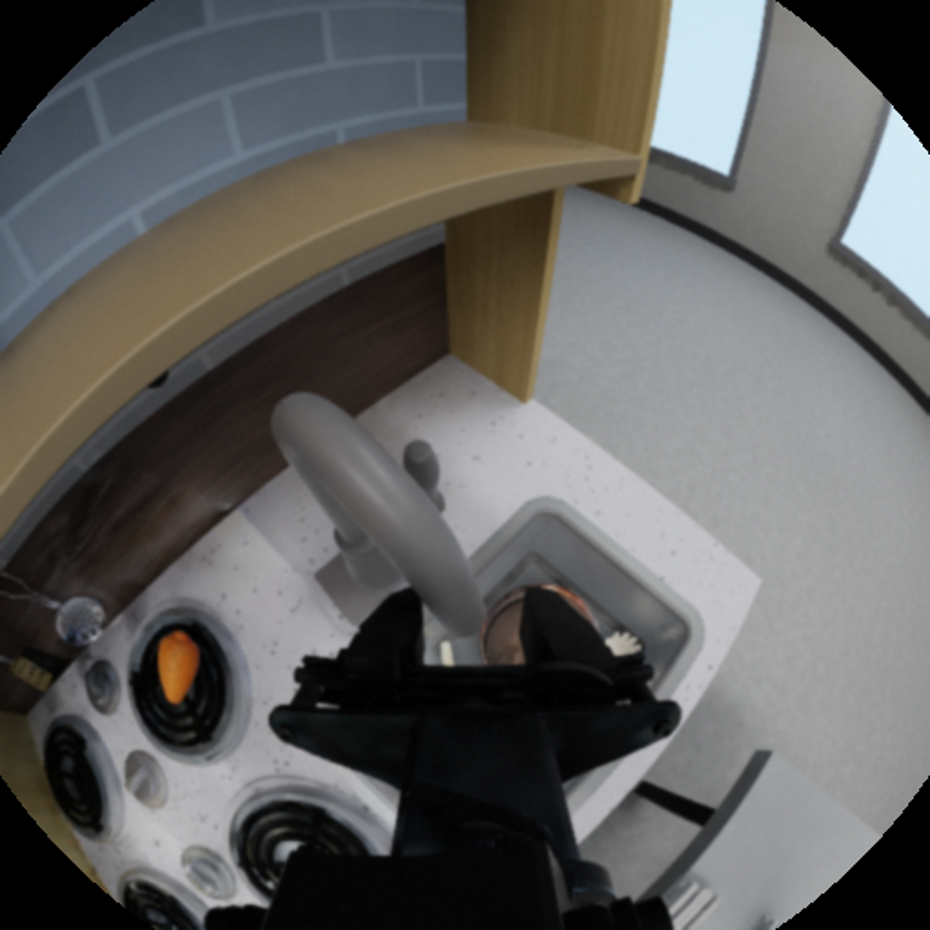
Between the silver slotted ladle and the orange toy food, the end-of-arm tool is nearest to the orange toy food.
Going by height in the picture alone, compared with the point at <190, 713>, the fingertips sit higher.
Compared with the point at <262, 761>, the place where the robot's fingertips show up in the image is higher.
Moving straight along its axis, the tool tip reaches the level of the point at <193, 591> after 118 millimeters.
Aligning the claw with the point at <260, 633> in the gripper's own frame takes 159 millimeters to the left and 85 millimeters down.
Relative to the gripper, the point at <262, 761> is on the left.
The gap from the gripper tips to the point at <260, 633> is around 207 millimeters.
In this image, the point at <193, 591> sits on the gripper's left.
